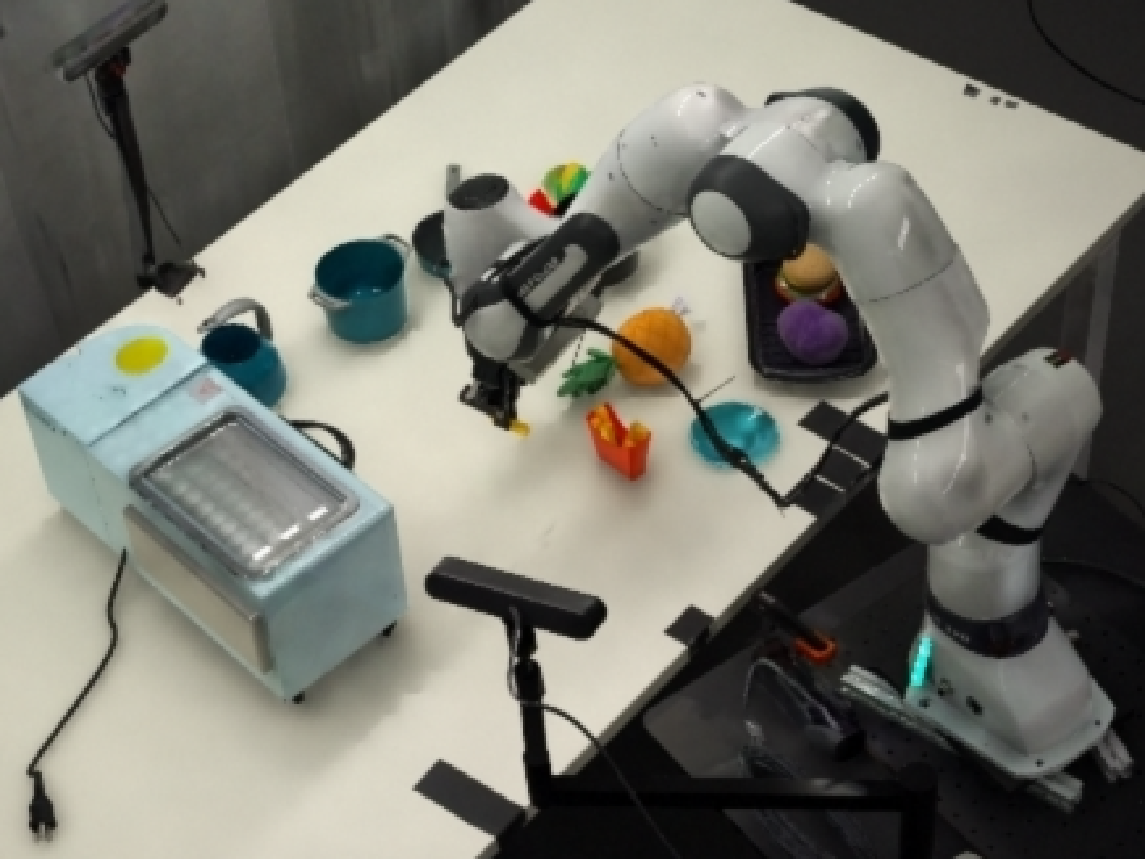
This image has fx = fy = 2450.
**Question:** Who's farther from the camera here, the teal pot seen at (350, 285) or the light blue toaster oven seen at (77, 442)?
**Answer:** The teal pot.

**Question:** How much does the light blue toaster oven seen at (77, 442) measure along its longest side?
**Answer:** ~0.49 metres.

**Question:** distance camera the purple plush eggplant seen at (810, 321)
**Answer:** ~2.95 metres.

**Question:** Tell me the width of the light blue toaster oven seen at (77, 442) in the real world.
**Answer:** ~0.24 metres.

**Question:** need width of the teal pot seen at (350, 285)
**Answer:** ~0.12 metres.

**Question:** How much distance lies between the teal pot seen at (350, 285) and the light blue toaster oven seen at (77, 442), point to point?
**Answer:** ~0.54 metres.

